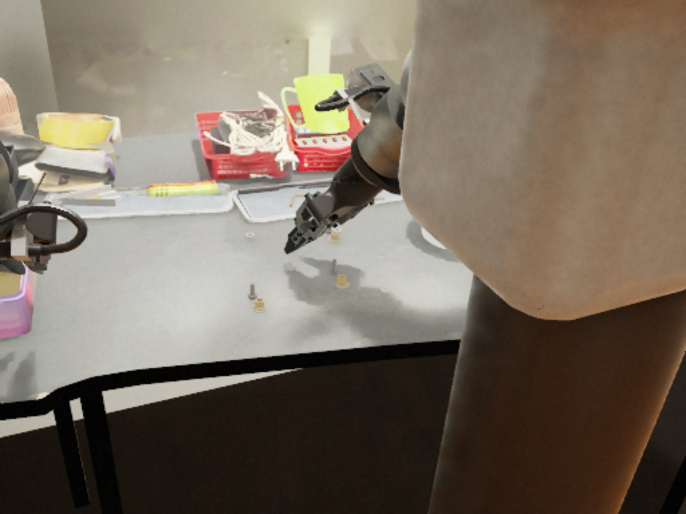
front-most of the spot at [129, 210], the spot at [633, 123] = The spot at [633, 123]
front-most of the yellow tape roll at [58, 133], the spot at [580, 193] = The spot at [580, 193]
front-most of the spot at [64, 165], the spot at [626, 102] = The spot at [626, 102]
